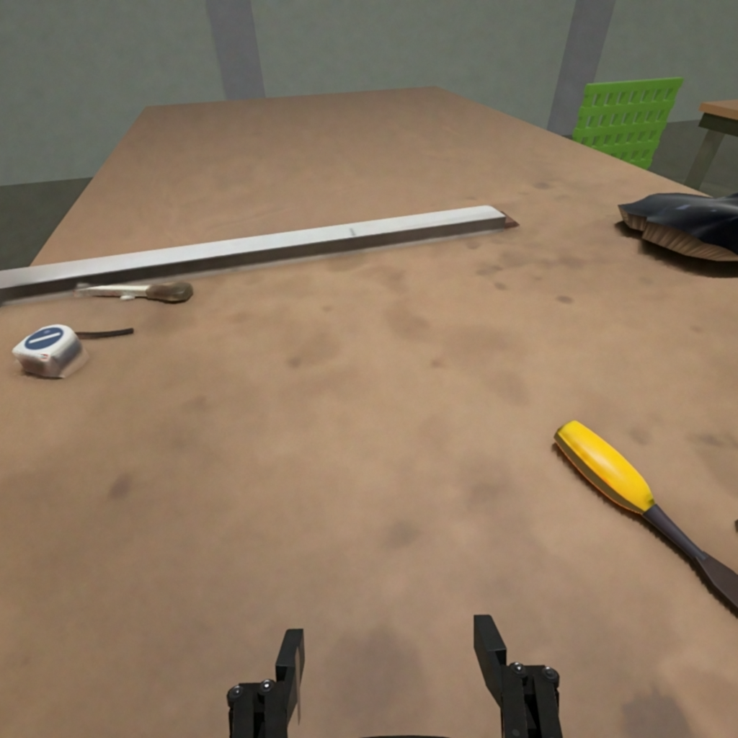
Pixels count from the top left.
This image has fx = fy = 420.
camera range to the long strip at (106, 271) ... 58.3 cm
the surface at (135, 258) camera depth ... 60.6 cm
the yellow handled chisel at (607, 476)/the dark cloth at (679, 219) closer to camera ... The yellow handled chisel
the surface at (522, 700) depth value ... 13.7 cm
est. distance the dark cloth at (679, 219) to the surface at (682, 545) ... 50.0 cm
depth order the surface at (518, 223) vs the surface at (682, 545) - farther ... The surface at (518, 223)
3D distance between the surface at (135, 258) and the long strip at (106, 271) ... 4.3 cm
